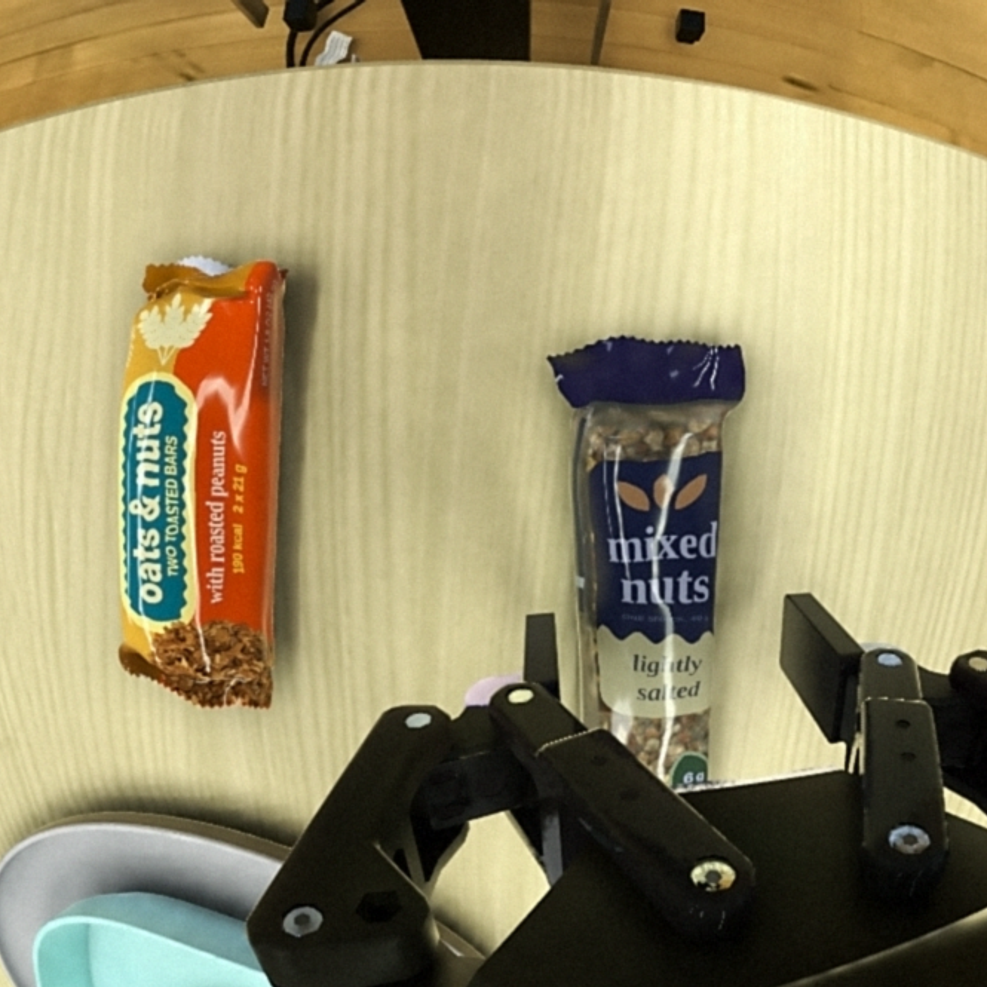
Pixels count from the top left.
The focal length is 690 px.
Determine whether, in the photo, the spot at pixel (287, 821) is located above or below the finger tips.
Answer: In the photo, the spot at pixel (287, 821) is below the finger tips.
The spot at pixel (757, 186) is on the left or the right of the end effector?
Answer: I'd say right.
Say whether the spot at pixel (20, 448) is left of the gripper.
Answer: yes
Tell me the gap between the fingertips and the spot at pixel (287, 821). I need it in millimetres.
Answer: Roughly 141 millimetres.
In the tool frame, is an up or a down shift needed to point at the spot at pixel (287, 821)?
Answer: Move the gripper down.
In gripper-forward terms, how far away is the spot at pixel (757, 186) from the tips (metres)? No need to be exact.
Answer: 0.02 metres.
